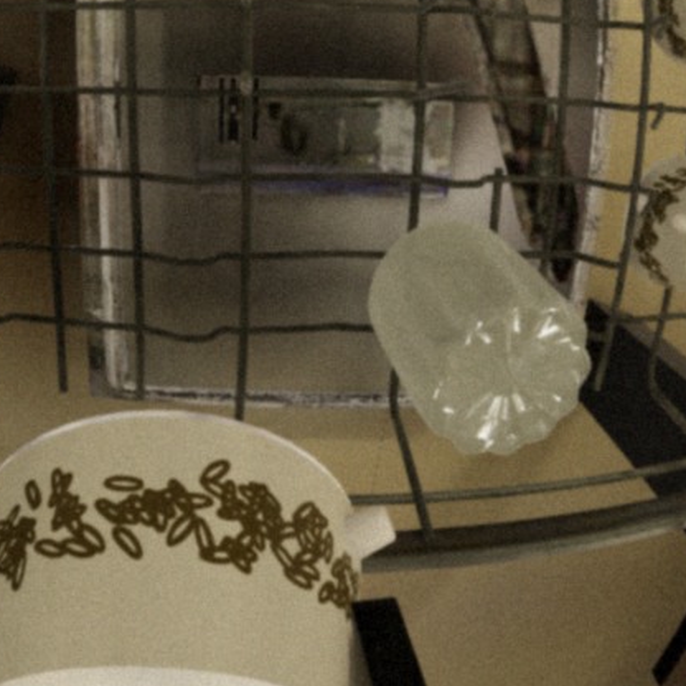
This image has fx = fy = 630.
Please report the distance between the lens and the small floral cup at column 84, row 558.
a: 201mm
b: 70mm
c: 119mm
b
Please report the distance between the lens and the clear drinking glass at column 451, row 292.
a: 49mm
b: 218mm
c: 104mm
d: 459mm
b
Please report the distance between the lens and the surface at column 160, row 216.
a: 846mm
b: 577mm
b
